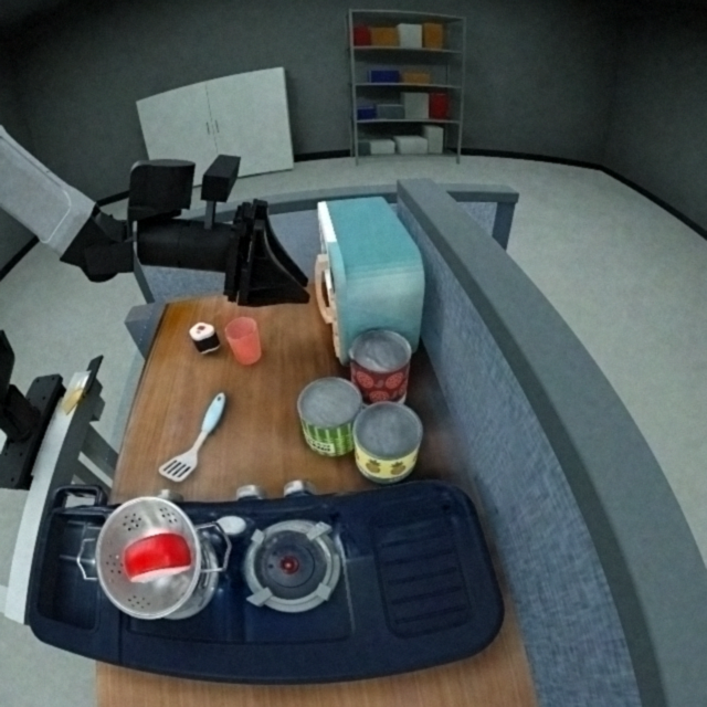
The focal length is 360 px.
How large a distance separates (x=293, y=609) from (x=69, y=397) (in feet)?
1.50

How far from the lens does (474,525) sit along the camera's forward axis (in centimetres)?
25.5

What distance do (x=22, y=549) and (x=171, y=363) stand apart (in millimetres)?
339

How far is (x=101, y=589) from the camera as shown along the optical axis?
206mm

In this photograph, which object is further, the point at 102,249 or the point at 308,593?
the point at 102,249

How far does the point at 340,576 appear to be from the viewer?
0.774ft

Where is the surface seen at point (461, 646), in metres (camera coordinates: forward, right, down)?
(0.186, 0.077, 0.210)

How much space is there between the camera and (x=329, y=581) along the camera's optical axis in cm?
22.9

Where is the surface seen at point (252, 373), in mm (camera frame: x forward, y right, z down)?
(446, -130, 26)

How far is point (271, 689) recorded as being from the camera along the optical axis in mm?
193

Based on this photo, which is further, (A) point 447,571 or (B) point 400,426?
(B) point 400,426

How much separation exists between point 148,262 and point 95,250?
2.62 inches

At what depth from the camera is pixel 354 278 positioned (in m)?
0.34

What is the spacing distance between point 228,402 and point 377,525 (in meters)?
0.24

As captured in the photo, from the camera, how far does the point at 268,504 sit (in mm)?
277

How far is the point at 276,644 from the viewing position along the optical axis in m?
0.19
